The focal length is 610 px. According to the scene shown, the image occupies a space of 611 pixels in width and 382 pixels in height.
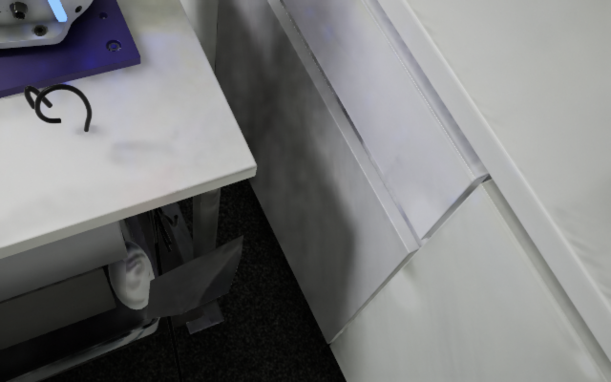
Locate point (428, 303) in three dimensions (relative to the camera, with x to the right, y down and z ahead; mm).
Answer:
(151, 138, 749)

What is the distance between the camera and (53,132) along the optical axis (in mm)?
651

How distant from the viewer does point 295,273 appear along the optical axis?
1246mm

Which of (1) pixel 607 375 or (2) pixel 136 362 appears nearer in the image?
(1) pixel 607 375

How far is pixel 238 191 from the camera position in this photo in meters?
1.46

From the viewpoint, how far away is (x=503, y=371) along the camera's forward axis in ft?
2.11

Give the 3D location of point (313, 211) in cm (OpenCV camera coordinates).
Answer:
(1.4, 3.4, 101.7)

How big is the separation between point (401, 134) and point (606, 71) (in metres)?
0.21

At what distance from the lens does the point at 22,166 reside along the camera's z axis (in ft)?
2.06

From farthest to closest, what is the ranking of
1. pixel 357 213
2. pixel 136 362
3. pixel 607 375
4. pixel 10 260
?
pixel 136 362, pixel 357 213, pixel 10 260, pixel 607 375

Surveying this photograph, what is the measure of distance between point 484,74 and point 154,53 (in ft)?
1.26

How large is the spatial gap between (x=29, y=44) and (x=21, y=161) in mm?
135

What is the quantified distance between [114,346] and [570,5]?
899mm

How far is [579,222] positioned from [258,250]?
967 mm

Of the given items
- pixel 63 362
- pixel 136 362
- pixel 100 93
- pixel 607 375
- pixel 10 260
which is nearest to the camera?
pixel 607 375

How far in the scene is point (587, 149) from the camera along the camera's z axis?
0.53 metres

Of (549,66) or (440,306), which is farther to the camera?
(440,306)

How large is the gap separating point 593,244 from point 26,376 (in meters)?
0.89

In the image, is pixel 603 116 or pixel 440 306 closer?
pixel 603 116

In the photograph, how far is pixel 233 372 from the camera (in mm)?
1270

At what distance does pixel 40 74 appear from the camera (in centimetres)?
66.7

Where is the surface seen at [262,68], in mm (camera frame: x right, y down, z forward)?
(-72, -205, 1012)

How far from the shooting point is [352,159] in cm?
80.6
